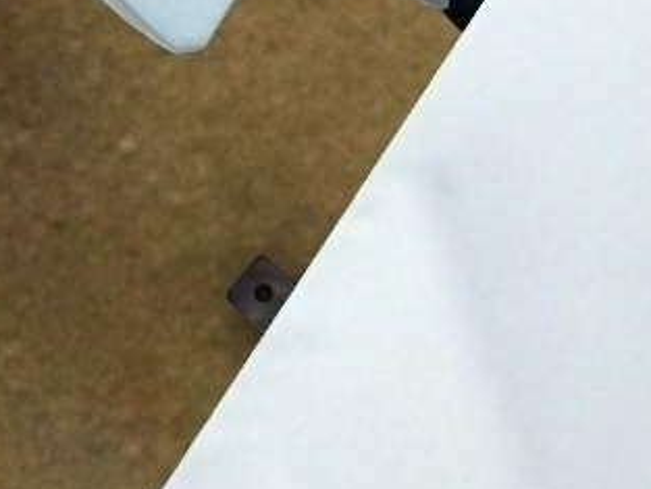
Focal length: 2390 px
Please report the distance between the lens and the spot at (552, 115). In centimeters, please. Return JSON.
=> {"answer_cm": 81.8}
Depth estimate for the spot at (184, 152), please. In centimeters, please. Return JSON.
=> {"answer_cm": 146.6}
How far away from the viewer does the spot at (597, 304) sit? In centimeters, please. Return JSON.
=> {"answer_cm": 81.4}
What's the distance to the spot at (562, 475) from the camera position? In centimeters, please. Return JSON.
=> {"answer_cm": 81.2}
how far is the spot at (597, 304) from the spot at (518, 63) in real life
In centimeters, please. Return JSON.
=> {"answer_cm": 8.6}
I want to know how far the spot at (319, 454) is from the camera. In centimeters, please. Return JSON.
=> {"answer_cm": 81.8}
